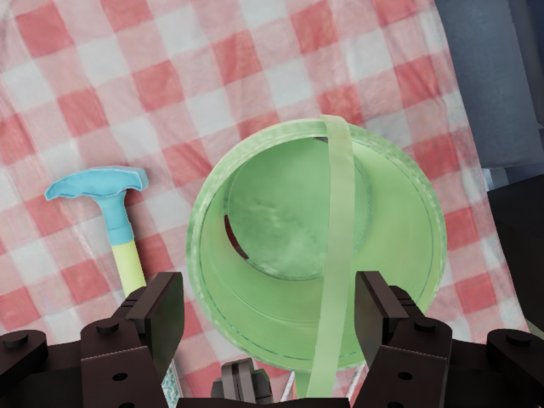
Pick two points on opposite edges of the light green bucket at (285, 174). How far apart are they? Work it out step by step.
Physical size ≈ 14.2 cm
Edges: (216, 329), (411, 158)
Apparent size = √((411 − 216)² + (329 − 158)²) = 259 px
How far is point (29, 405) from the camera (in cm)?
9.8
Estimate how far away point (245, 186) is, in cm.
35.8
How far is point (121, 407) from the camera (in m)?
0.071
